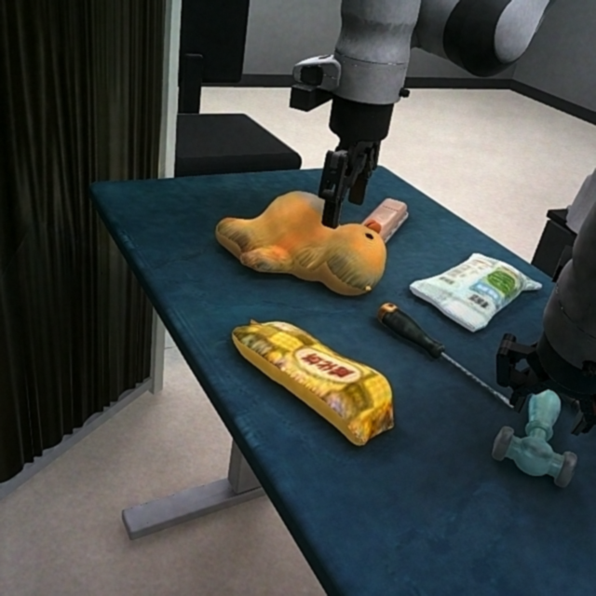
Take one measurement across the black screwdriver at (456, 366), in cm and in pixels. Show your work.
True size ≈ 19.8 cm
Edge pixels: (379, 307), (511, 408)
Apparent size = √((511 − 379)² + (408 − 307)²) = 166 px
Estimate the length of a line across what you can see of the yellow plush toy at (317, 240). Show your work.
True size ≈ 22.7 cm
Edge pixels: (232, 217), (385, 260)
Apparent size = √((385 − 232)² + (260 − 217)²) = 159 px
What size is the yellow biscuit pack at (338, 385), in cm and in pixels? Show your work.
True size ≈ 18.9 cm
Edge pixels: (258, 323), (392, 428)
Apparent size = √((392 − 258)² + (428 − 323)²) = 170 px
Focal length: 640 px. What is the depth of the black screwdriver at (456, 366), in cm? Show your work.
Depth = focal length × true size ÷ apparent size = 640 × 19.8 ÷ 166 = 76.3 cm
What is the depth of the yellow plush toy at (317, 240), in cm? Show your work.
Depth = focal length × true size ÷ apparent size = 640 × 22.7 ÷ 159 = 91.4 cm
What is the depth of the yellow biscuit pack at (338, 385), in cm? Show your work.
Depth = focal length × true size ÷ apparent size = 640 × 18.9 ÷ 170 = 71.2 cm
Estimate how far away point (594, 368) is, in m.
0.490
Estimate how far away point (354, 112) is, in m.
0.757
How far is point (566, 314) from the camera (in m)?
0.484
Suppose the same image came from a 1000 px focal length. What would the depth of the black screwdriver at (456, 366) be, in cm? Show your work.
Depth = focal length × true size ÷ apparent size = 1000 × 19.8 ÷ 166 = 119.3 cm
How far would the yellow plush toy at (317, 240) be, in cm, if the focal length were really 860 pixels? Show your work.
Depth = focal length × true size ÷ apparent size = 860 × 22.7 ÷ 159 = 122.8 cm
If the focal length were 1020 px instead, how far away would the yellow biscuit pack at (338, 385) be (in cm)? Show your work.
Depth = focal length × true size ÷ apparent size = 1020 × 18.9 ÷ 170 = 113.4 cm
